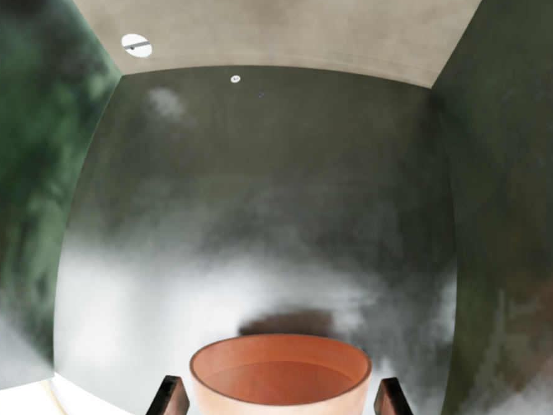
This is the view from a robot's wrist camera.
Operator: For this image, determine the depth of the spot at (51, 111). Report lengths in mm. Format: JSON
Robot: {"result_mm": 130}
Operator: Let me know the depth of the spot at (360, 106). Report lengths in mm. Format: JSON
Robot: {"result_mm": 172}
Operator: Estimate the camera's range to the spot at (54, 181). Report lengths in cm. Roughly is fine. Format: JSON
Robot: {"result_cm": 15}
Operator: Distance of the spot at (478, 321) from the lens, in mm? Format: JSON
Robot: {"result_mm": 102}
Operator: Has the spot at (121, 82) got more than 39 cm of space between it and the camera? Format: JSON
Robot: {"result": false}
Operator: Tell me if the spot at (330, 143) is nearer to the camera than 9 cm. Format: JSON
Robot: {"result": false}
